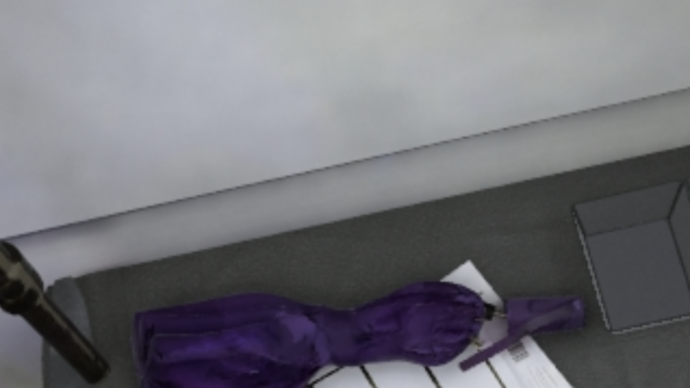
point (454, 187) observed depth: 1.44 meters
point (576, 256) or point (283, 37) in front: point (283, 37)
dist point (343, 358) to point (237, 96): 0.29 meters
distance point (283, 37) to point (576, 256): 0.43 meters
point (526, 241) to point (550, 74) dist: 0.22 meters
